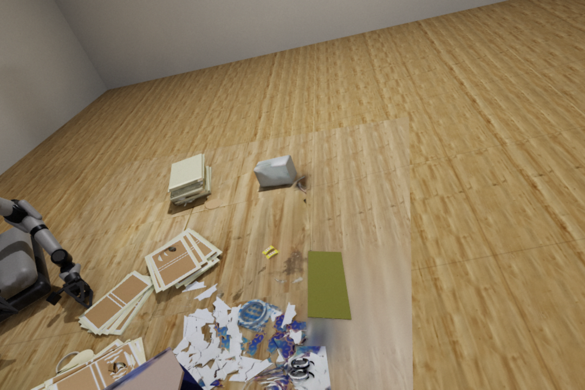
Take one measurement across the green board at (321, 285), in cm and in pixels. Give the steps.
Actual span ≈ 13.6 cm
Endpoints: (307, 285), (345, 285)
Apparent span = 345 − 307 = 38 px
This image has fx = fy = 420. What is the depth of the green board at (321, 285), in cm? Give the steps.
Distance from the camera = focal length × actual span / apparent span = 420 × 13.6 / 38 = 150.3 cm
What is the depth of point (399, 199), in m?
1.706
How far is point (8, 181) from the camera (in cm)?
299.5
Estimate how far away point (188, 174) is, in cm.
210.1
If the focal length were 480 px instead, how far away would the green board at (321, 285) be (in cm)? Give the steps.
Distance from the camera = focal length × actual span / apparent span = 480 × 13.6 / 38 = 171.8 cm
